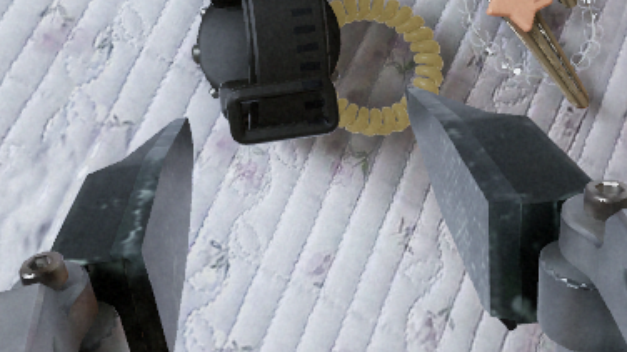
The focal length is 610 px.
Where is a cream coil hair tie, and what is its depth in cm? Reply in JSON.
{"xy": [419, 39], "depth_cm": 22.6}
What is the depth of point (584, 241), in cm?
7.0
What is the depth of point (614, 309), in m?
0.063
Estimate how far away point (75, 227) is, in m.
0.089
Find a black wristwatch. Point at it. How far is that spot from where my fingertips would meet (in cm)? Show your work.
Where the fingertips would meet: pixel (296, 115), depth ≈ 14.0 cm
Black wristwatch: pixel (267, 29), depth ≈ 16.4 cm
Forward = object depth − fingertip depth = 16.4 − 14.0 = 2.4 cm
Right of the fingertips ≈ -0.7 cm
Down from the fingertips ≈ -2.2 cm
Straight-line distance = √(forward² + right² + down²) = √(2.4² + (-0.7)² + (-2.2)²) = 3.3 cm
